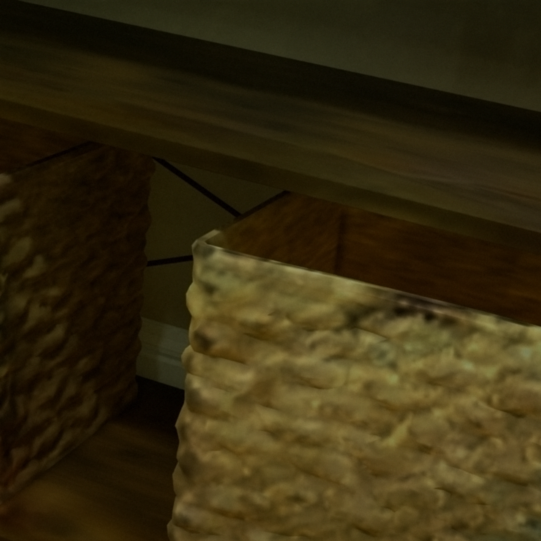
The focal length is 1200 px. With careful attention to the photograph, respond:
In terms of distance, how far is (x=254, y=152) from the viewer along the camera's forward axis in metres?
0.83

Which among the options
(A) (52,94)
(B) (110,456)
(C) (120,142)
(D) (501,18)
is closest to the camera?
(C) (120,142)

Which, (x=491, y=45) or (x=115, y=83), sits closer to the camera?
(x=115, y=83)

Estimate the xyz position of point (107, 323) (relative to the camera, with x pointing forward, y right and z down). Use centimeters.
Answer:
(115.3, -15.7, 5.1)

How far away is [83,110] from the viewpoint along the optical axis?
879mm

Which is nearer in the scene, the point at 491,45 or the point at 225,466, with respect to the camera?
the point at 225,466

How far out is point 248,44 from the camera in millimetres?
1180

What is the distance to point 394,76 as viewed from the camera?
1.13 m

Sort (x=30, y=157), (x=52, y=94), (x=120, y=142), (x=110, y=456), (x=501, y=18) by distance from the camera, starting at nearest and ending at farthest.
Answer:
(x=120, y=142) → (x=52, y=94) → (x=501, y=18) → (x=110, y=456) → (x=30, y=157)

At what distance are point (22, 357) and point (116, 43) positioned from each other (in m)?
0.30

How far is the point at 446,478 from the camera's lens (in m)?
0.83

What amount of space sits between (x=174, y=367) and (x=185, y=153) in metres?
0.52

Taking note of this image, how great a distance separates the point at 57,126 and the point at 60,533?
36.4cm

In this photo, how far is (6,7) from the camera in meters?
1.19

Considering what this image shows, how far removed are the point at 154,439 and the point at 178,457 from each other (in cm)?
27.9

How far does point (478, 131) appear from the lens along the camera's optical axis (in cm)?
96.2

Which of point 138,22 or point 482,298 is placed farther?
point 138,22

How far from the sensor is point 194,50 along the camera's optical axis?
1115mm

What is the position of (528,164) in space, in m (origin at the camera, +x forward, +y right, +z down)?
(0.891, 0.191, -0.079)

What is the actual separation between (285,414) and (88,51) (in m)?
0.39

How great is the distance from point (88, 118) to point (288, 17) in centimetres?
35.4

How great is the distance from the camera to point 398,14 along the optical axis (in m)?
1.11

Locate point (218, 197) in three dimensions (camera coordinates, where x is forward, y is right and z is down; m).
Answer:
(1.244, -0.054, -0.076)
